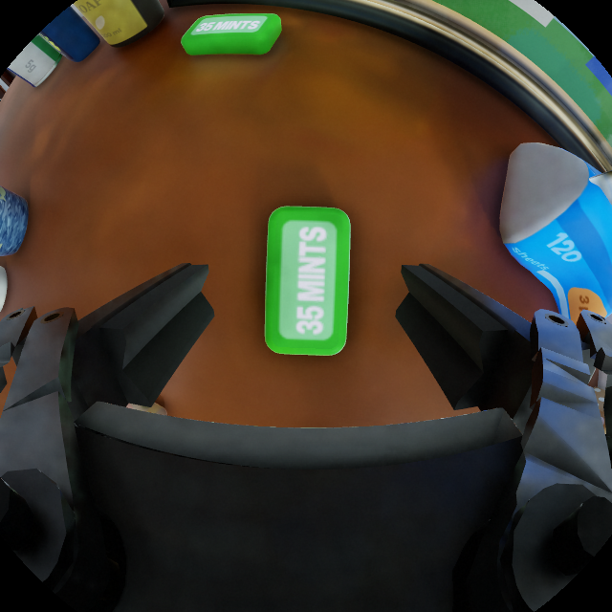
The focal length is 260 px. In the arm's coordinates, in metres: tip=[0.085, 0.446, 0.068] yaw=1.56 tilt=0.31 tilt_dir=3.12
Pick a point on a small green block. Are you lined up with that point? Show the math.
Small green block: pixel (297, 252)
Going straight down, the gripper lands at: (305, 282)
Gap right in the picture ≈ -0.004 m
Gap up in the picture ≈ 0.015 m
Picture right, in the arm's axes = (cos(yaw), sin(yaw)) = (cos(1.56), sin(1.56)) = (0.011, 1.000)
Picture up, in the arm's axes = (-sin(yaw), cos(yaw)) = (-1.000, 0.011)
Move = gap right * picture right + gap up * picture up = -0.004 * (0.011, 1.000) + 0.015 * (-1.000, 0.011) = (-0.015, -0.004) m
Target = tip + move = (0.085, 0.446) + (-0.015, -0.004) = (0.070, 0.442) m
Distance to move = sqrt((-0.015)^2 + (-0.004)^2) = 0.016 m
Lined up (within 0.02 m)? 0.016 < 0.02, so yes
